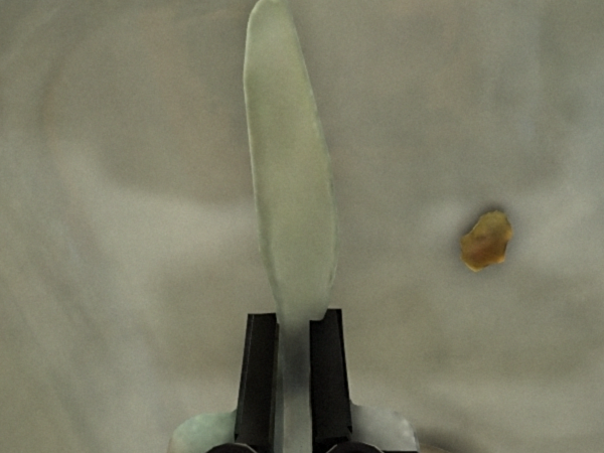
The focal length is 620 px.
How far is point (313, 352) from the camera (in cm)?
12.4
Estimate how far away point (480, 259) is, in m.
0.190
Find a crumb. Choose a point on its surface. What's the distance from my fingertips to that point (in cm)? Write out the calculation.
Where the fingertips would meet: pixel (299, 341), depth ≈ 14.3 cm
Crumb: pixel (490, 245), depth ≈ 18.8 cm
Forward = object depth - fingertip depth = 18.8 - 14.3 = 4.5 cm
Right of the fingertips ≈ 5.7 cm
Down from the fingertips ≈ -1.7 cm
Distance = √(forward² + right² + down²) = √(4.5² + 5.7² + (-1.7)²) = 7.5 cm
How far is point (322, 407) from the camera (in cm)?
11.2
